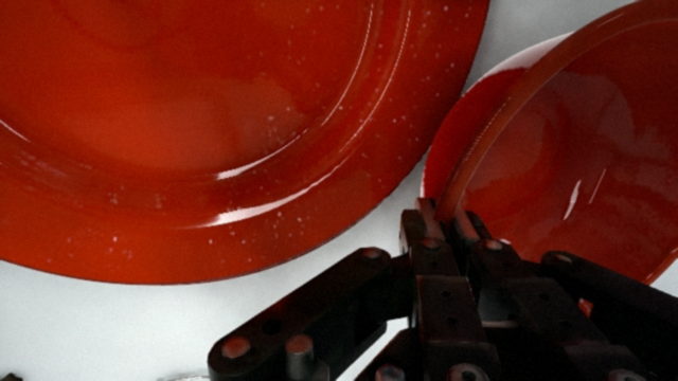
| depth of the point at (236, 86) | 18.4 centimeters. |
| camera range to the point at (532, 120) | 21.1 centimeters. |
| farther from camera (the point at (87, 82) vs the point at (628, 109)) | The point at (628, 109). |
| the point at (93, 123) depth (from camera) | 17.7 centimeters. |
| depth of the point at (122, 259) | 19.1 centimeters. |
